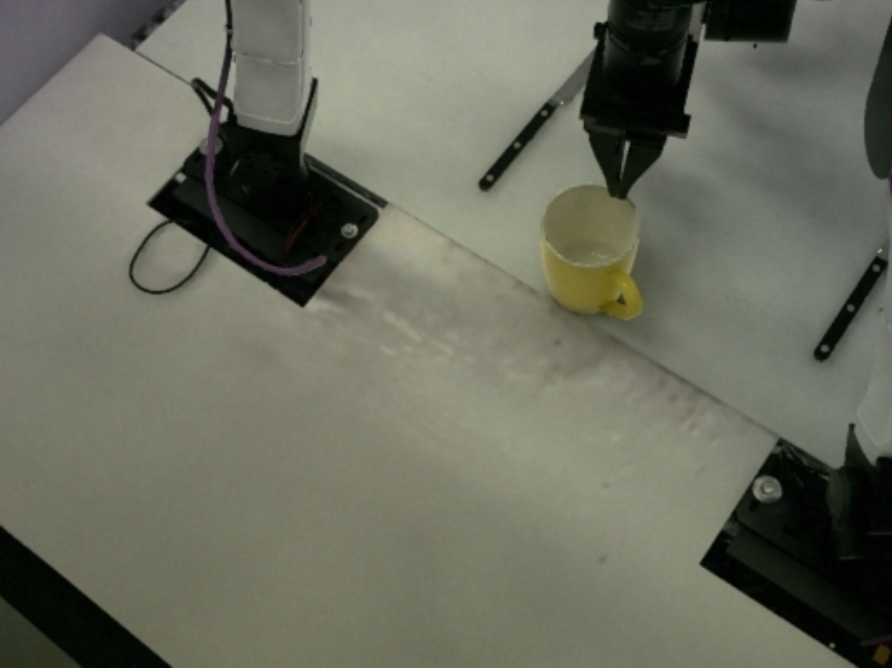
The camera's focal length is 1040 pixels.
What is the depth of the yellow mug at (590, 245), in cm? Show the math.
Real span ≈ 11.8 cm
Endpoints: (589, 182), (592, 313)
Apparent span = sqrt((592 - 589)^2 + (313 - 182)^2) = 131 px
Depth = focal length * real span / apparent span = 1040 * 11.8 / 131 = 93.7 cm
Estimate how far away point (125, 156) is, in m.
1.036
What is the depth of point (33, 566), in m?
0.909
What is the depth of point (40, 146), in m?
1.049
